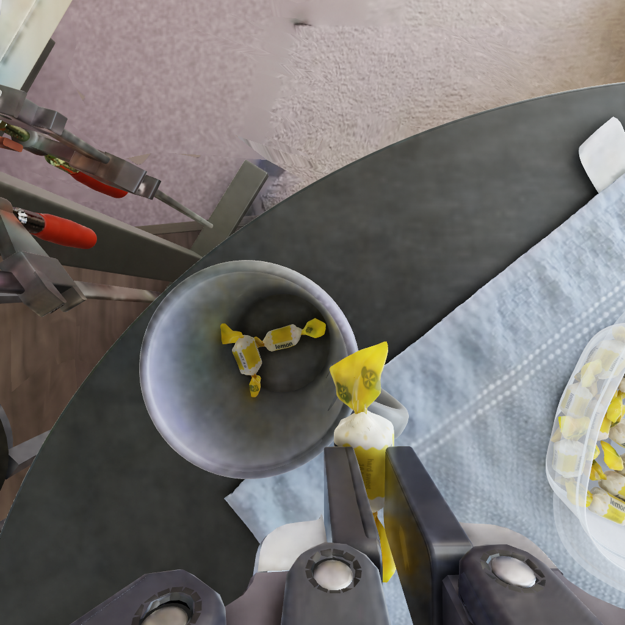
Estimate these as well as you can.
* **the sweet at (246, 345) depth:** 22 cm
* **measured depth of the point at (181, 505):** 25 cm
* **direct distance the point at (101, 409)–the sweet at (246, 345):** 13 cm
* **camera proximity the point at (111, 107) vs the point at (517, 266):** the point at (517, 266)
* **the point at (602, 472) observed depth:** 23 cm
